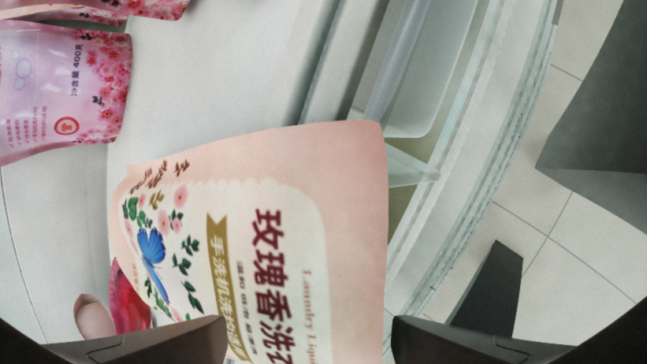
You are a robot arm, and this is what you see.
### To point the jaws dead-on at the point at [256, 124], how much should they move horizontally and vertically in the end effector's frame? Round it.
2 centimeters left; 7 centimeters up

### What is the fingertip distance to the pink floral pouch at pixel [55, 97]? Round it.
27 centimeters

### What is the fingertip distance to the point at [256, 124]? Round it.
8 centimeters

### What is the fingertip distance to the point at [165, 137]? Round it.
15 centimeters

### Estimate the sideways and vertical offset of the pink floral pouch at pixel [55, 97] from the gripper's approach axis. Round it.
21 centimeters left; 13 centimeters up

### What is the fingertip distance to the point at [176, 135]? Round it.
13 centimeters

